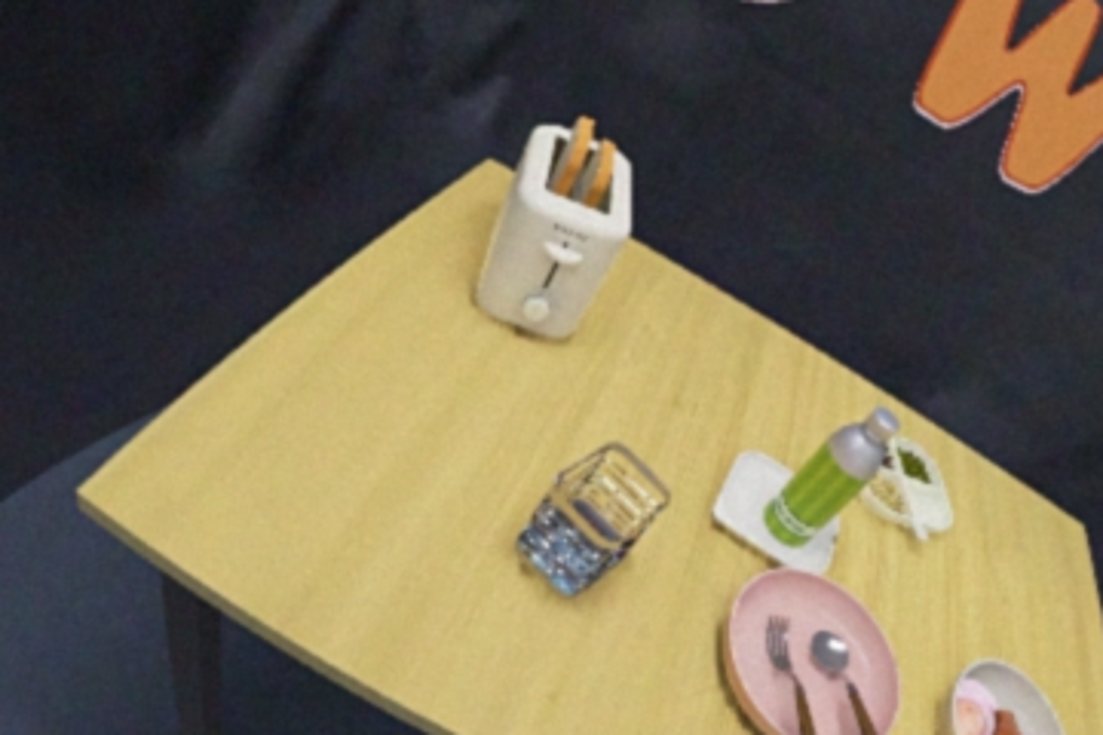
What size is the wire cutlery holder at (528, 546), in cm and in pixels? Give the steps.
Physical span ≈ 13.4 cm
Opposite edges: (533, 573), (644, 462)
Apparent span = sqrt((644 - 533)^2 + (573 - 462)^2) = 157 px
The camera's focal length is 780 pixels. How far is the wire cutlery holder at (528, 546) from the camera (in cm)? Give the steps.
Depth = focal length * physical span / apparent span = 780 * 13.4 / 157 = 66.6 cm
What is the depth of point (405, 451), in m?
0.685
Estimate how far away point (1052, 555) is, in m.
1.030
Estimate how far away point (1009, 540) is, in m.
1.005
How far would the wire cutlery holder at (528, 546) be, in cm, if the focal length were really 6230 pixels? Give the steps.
Depth = focal length * physical span / apparent span = 6230 * 13.4 / 157 = 531.7 cm
